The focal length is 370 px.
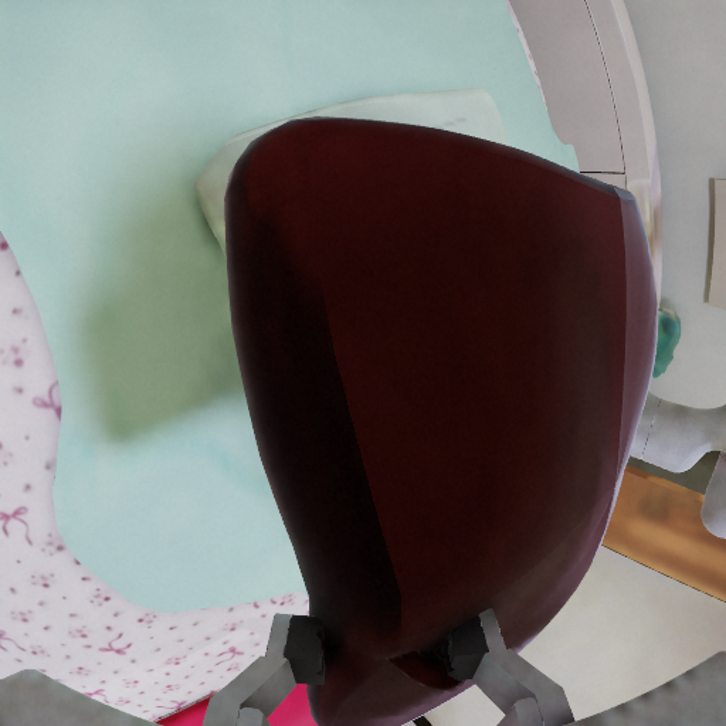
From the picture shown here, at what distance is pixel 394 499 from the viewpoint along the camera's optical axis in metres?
0.065

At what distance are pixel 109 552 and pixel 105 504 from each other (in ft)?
0.116

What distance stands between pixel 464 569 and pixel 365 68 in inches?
10.16

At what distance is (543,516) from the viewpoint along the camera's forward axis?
8.8 centimetres

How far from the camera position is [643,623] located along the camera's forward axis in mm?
963

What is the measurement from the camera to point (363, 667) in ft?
0.270

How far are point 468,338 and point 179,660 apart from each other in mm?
333

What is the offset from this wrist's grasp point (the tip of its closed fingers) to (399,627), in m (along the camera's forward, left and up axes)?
(-0.021, -0.002, 0.016)

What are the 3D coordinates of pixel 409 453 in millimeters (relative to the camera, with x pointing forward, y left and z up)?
(65, -8, -16)

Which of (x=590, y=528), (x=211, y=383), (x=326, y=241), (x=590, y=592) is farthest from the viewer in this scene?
(x=590, y=592)

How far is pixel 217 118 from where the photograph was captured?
0.477 ft

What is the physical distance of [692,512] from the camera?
846mm

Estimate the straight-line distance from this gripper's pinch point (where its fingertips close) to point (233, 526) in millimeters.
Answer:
148

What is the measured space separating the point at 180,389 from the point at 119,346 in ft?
0.126

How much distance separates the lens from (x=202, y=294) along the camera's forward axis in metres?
0.167

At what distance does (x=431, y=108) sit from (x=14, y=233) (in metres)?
0.238

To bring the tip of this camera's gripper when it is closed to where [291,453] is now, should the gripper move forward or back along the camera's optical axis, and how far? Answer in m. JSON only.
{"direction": "back", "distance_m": 0.030}

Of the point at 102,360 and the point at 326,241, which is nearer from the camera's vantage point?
the point at 326,241

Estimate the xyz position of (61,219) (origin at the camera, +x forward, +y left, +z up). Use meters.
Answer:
(0.116, 0.131, 0.063)

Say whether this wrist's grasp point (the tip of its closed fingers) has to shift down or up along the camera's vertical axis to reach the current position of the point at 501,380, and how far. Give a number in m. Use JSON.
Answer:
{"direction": "up", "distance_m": 0.076}

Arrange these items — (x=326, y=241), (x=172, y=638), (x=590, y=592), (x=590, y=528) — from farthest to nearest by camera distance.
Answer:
(x=590, y=592) > (x=172, y=638) > (x=590, y=528) > (x=326, y=241)

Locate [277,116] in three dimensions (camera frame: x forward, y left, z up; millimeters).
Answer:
(164, 45, 130)

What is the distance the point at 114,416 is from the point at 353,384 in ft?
0.501

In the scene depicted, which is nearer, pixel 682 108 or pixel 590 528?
pixel 590 528

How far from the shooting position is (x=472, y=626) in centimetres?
8.4

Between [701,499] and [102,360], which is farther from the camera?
[701,499]

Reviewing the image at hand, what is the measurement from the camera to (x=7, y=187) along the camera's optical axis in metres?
0.095
